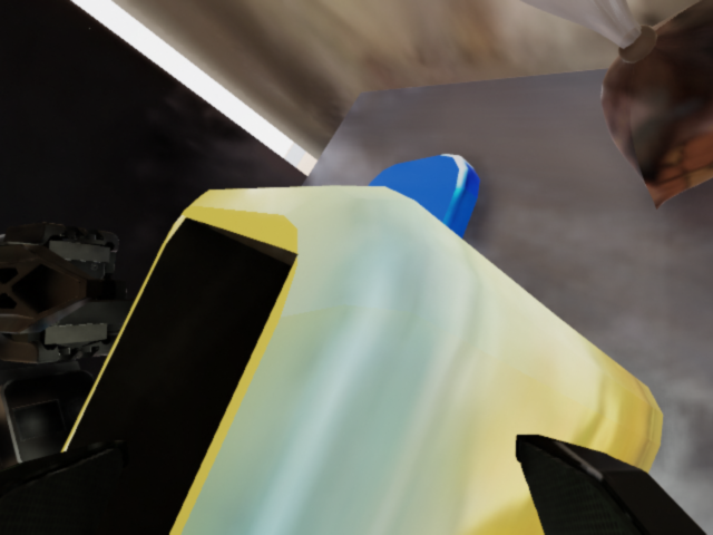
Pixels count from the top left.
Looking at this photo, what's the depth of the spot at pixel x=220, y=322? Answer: Around 18.6 centimeters
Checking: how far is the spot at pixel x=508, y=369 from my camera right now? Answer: Around 8.6 centimeters
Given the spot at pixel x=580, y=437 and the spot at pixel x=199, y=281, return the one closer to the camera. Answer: The spot at pixel x=580, y=437
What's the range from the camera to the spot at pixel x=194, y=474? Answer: Around 19.1 centimeters
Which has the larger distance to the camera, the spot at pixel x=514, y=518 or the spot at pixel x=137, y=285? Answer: The spot at pixel x=137, y=285
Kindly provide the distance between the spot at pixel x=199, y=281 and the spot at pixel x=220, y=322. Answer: Around 2.0 centimeters
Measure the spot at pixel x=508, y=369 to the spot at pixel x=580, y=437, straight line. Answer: Around 4.3 centimeters
